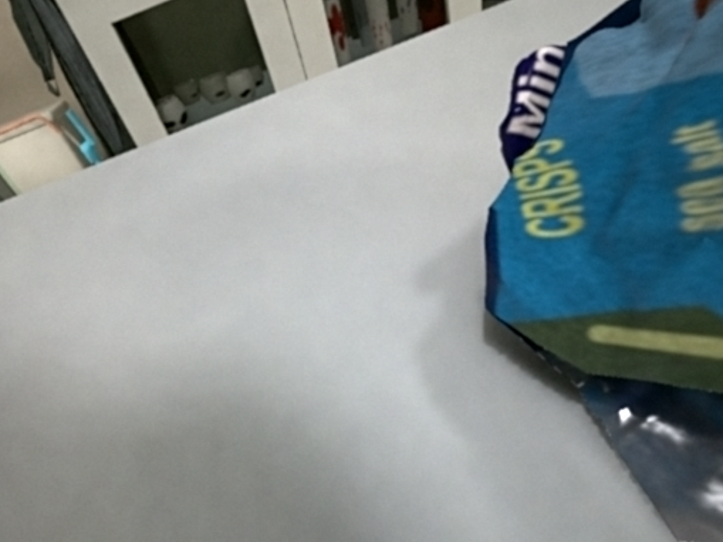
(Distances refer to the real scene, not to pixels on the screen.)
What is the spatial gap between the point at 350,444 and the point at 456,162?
0.164 m

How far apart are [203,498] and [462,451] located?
7.0 cm

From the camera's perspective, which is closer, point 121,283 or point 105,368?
point 105,368

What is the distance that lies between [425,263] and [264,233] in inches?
3.63

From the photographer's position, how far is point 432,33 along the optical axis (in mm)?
480

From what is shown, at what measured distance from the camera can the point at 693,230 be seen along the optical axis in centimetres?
8.4

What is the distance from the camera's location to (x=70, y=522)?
0.362 ft

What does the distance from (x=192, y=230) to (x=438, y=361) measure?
177 millimetres

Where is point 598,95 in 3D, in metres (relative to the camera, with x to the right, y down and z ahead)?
(0.056, -0.041, 0.118)

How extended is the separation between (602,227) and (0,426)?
0.209m

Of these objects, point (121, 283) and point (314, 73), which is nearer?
point (121, 283)

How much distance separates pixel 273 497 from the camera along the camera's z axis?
10.6cm

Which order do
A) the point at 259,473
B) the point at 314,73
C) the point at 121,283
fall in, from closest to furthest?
the point at 259,473
the point at 121,283
the point at 314,73

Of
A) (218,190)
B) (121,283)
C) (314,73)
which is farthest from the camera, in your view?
(314,73)

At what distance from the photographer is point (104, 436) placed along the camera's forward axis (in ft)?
0.442

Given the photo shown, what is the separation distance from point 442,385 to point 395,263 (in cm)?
6.4

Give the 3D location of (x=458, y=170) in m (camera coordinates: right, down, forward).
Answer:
(0.045, -0.048, 0.227)

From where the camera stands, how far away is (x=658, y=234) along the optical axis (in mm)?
89

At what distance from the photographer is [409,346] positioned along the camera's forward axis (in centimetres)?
13.9

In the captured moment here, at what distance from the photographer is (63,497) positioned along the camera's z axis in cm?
11.8

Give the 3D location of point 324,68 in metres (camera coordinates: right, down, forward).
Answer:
(-0.085, -0.419, 0.960)

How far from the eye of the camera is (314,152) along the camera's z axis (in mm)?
299

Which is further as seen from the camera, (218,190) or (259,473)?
(218,190)
